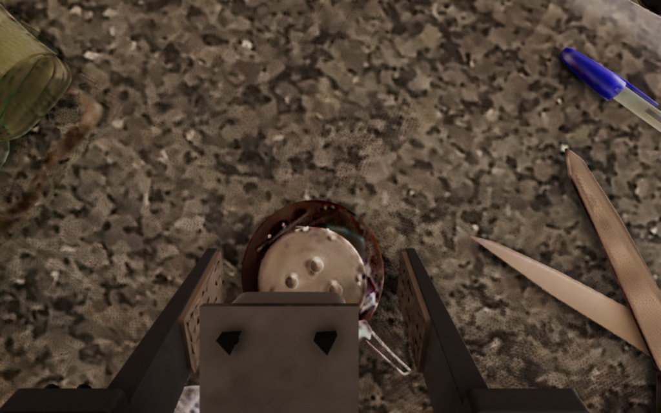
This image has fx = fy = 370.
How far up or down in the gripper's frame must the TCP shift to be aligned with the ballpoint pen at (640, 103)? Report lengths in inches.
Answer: up by 2.7
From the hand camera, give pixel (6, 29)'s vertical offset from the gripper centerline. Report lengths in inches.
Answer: up by 4.0
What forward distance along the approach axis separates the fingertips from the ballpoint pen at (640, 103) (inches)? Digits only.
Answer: 2.0
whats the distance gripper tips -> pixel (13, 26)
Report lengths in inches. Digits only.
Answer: 7.1
